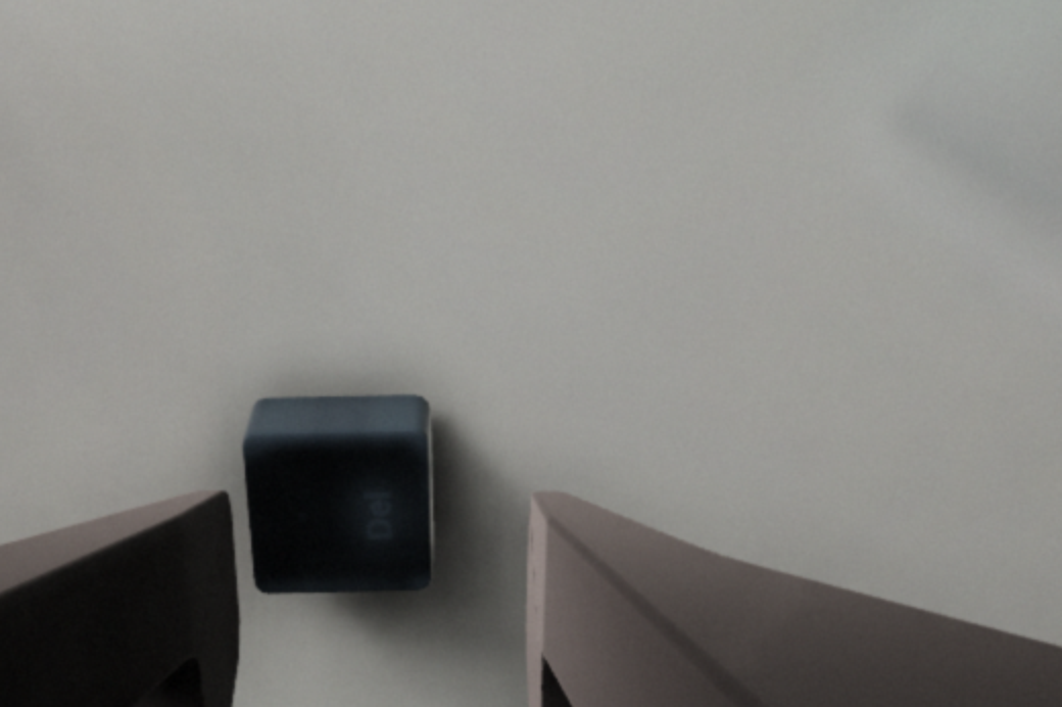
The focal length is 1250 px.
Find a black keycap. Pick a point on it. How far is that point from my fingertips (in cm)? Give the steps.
Where the fingertips would meet: at (381, 566), depth ~ 9.9 cm
Black keycap: at (366, 454), depth ~ 10.6 cm
Ahead = object depth - fingertip depth = 10.6 - 9.9 = 0.7 cm
Right of the fingertips ~ -0.2 cm
Down from the fingertips ~ -0.8 cm
Total distance = sqrt(ahead**2 + right**2 + down**2) = sqrt(0.7**2 + (-0.2)**2 + (-0.8)**2) = 1.1 cm
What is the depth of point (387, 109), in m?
0.104
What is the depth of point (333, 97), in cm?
10.3
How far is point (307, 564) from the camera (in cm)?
10.9
